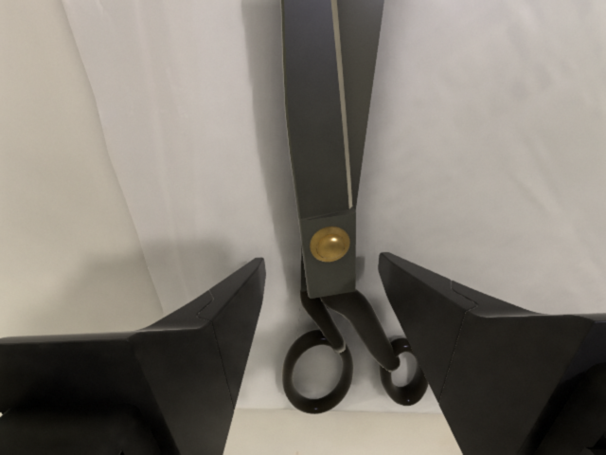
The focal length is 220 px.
Q: Depth comparison between pixel (189, 106) and pixel (136, 274): which is farther?
A: pixel (136, 274)
Q: Work out how far the black large scissors at (332, 167) is from the camera's viewpoint.
A: 8.4 cm
Q: What depth would a depth sensor at the camera report for pixel (117, 17)?
A: 8.1 cm
